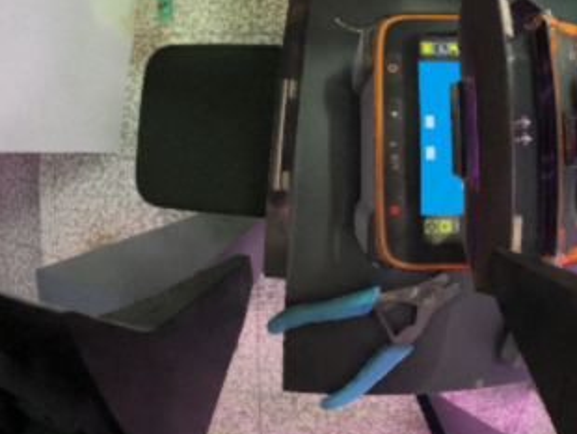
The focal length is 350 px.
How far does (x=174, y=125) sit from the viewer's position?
582mm

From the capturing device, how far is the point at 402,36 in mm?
159

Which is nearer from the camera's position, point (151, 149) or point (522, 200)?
point (522, 200)

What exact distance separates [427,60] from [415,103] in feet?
0.078

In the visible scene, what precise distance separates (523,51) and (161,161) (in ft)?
1.884

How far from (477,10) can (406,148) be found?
7.7 centimetres

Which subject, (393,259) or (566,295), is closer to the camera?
(566,295)

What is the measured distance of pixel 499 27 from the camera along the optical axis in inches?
3.79

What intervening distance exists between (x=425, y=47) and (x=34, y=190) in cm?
149.7

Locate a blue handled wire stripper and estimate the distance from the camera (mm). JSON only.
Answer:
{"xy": [430, 291], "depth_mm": 244}

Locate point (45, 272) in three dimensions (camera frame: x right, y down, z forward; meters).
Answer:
(-0.233, 0.061, 0.285)

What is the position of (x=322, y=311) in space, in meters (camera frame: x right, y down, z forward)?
(0.023, 0.069, 0.249)

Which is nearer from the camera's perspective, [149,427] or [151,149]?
[149,427]

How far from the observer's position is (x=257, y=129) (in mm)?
567

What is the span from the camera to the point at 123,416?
0.050 m

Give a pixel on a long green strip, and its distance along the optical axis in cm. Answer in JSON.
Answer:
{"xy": [164, 8], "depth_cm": 95.4}

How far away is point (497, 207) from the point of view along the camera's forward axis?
10.9cm

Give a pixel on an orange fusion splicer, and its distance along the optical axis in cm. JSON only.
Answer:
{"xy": [455, 110], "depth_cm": 12.4}

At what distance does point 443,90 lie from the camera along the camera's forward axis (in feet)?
0.515

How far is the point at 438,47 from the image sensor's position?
154 mm
